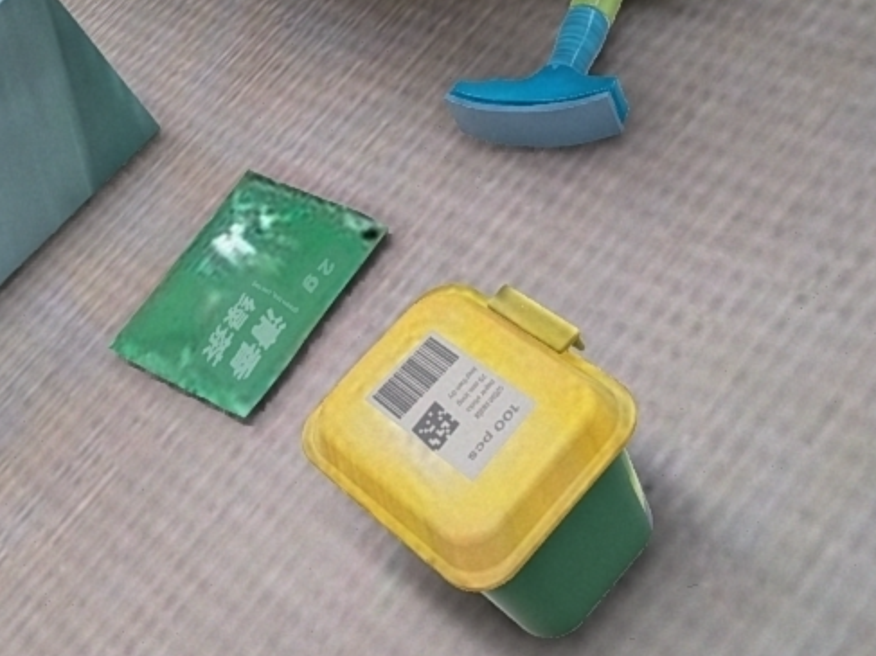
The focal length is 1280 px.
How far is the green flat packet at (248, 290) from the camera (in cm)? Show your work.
Physical size ≈ 10.0 cm
Endpoints: (175, 384), (321, 198)
Apparent size = √((321 − 175)² + (384 − 198)²) = 236 px
Distance = focal length × physical size / apparent size = 1280 × 10.0 / 236 = 54.2 cm
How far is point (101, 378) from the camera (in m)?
0.540
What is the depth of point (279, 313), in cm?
51.0
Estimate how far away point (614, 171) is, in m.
0.490
